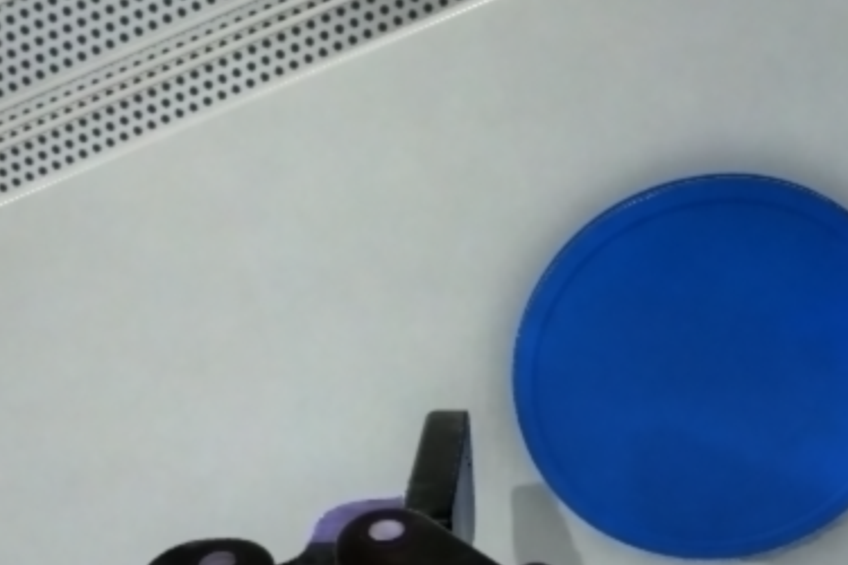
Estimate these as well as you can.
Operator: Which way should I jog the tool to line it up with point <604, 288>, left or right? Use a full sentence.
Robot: The lateral correction needed for point <604, 288> is to the left.
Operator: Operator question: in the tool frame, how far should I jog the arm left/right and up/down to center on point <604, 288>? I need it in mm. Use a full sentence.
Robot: To center point <604, 288> on the tool axis, the gripper moves 20 millimeters left and 22 millimeters up.
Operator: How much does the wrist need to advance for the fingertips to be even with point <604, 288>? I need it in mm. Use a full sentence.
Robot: The remaining forward travel before the fingers are even with point <604, 288> is 15 millimeters.
